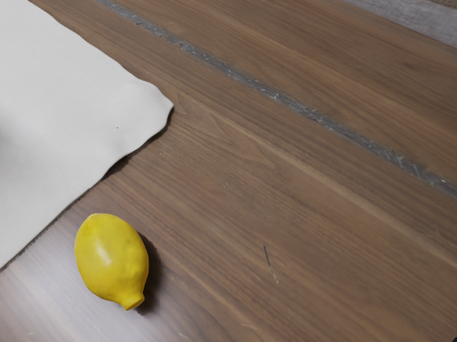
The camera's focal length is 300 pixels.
For the yellow lemon at (105, 250), the width is 5.9cm.
As far as I can tell, the yellow lemon at (105, 250) is 24.5cm from the camera.
